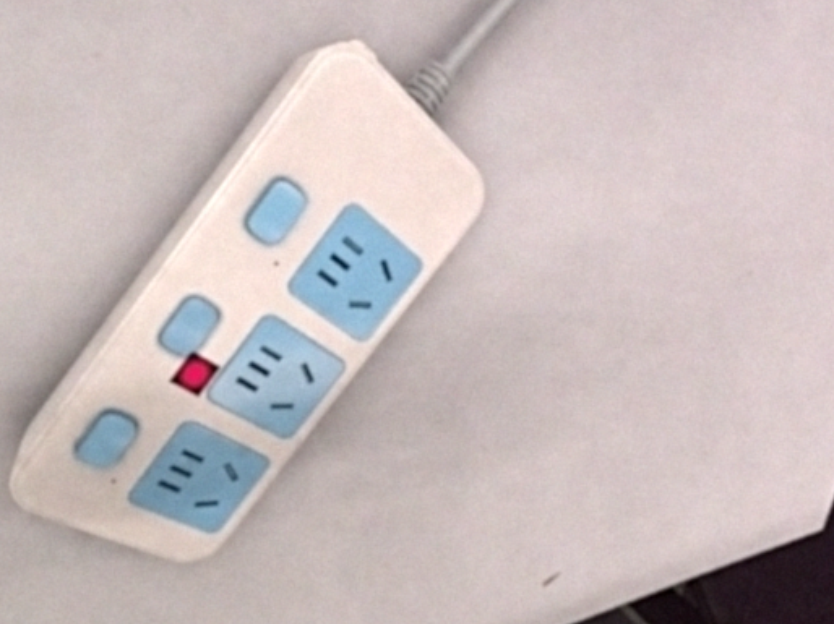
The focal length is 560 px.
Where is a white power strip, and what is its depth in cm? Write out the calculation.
Location: (182, 357)
Edges: (97, 534), (440, 63)
Apparent size = √((440 − 97)² + (534 − 63)²) = 583 px
Physical size ≈ 18.4 cm
Distance = focal length × physical size ÷ apparent size = 560 × 18.4 ÷ 583 = 17.7 cm
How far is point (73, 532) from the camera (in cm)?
20.8
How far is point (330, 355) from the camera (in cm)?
18.6
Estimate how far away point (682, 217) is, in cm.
26.1
